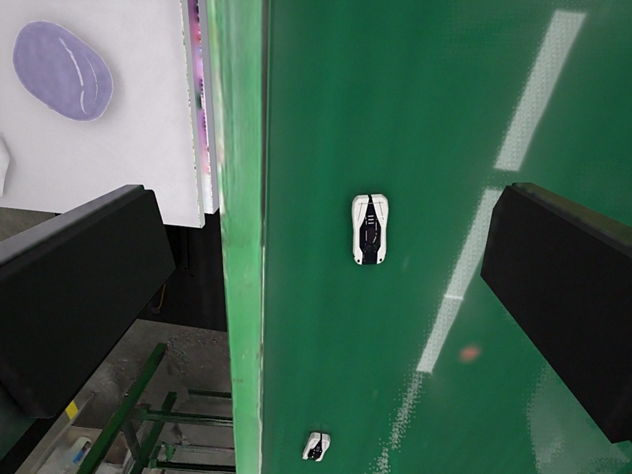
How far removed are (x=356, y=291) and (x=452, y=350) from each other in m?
0.152

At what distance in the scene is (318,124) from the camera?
0.244 m

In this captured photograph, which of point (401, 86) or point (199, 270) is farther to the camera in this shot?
point (199, 270)

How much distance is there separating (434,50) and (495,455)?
0.581 metres

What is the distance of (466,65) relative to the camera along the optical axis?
8.68 inches

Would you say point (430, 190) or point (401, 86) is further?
point (430, 190)

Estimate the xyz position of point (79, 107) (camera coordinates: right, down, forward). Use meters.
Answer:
(-0.154, -0.085, 0.192)

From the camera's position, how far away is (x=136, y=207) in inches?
2.49

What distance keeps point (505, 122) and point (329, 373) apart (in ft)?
1.117

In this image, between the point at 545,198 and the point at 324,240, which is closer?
the point at 545,198

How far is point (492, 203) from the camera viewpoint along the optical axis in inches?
10.68

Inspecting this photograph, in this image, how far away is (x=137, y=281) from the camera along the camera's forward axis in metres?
0.064

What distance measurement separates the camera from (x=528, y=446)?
1.490 feet

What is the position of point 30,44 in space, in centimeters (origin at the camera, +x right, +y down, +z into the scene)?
(-17.0, -11.5, 17.5)

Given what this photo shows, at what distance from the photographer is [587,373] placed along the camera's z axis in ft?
0.146

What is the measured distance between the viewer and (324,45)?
217mm

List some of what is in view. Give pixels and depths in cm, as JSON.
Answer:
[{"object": "toy car", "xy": [374, 212], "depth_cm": 26.4}, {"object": "lavender rounded case", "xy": [36, 45], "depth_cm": 17.5}]

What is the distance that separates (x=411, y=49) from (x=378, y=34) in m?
0.027
